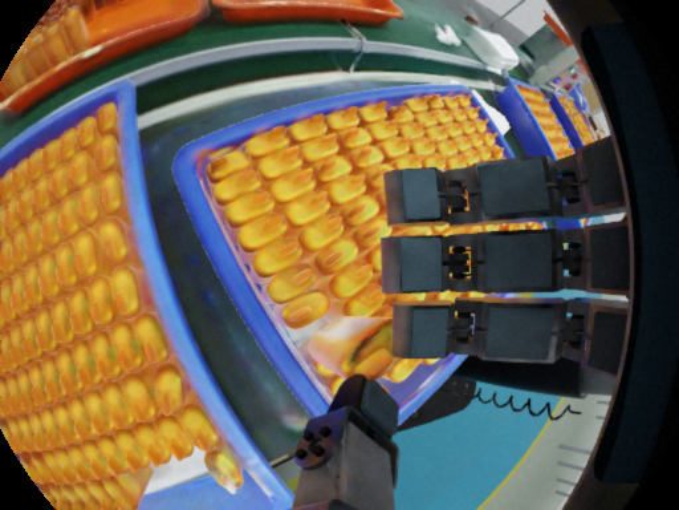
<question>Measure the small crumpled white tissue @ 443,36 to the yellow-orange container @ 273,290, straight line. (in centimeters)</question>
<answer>Approx. 58.0 cm</answer>
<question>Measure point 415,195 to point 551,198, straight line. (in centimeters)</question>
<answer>Approx. 6.0 cm</answer>
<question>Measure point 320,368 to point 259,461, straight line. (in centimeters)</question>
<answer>Approx. 9.6 cm</answer>
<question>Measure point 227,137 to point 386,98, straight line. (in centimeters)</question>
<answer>Approx. 19.2 cm</answer>
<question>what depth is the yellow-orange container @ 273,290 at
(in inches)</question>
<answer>Approx. 7.7 in</answer>
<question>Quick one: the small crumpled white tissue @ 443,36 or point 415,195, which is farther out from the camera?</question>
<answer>The small crumpled white tissue @ 443,36</answer>
